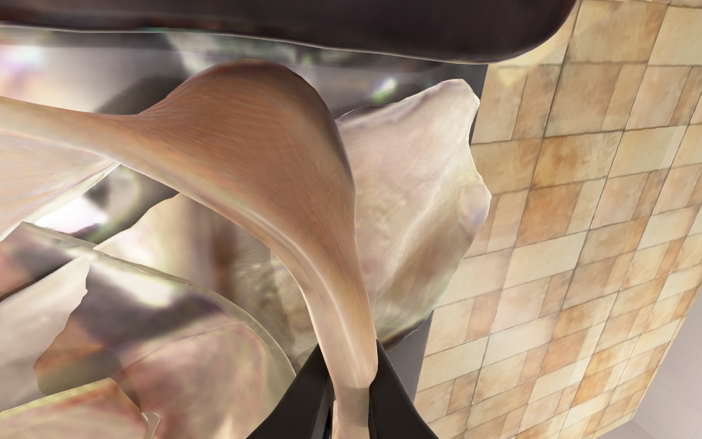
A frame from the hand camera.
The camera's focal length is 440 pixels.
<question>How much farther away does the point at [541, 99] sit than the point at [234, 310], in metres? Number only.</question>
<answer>1.37</answer>
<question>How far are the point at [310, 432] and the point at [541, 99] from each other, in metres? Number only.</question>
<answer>1.63</answer>
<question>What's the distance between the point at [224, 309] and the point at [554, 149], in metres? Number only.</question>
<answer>1.73</answer>
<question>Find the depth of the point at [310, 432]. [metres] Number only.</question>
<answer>0.07</answer>
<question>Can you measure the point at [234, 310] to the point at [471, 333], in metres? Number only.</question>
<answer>1.94</answer>
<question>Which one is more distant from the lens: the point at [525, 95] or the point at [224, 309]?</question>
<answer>point at [525, 95]</answer>
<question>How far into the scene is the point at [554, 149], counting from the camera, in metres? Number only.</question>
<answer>1.64</answer>
